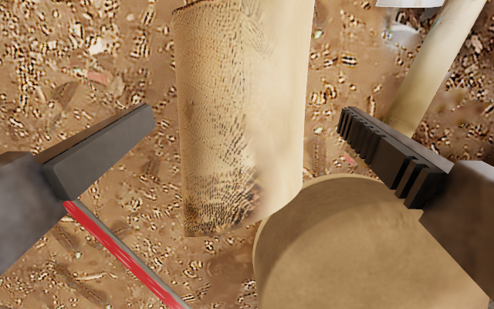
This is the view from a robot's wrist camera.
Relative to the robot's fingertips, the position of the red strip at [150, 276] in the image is lower.
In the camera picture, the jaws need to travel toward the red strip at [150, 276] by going down.
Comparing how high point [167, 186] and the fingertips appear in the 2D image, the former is lower.
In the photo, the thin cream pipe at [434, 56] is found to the right of the gripper.
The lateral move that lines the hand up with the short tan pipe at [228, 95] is 1.0 cm to the left.
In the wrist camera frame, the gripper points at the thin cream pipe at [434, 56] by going up.
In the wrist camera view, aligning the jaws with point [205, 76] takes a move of 2.2 cm to the left and 1.6 cm up.
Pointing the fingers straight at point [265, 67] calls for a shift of 0.9 cm to the right and 2.1 cm up.
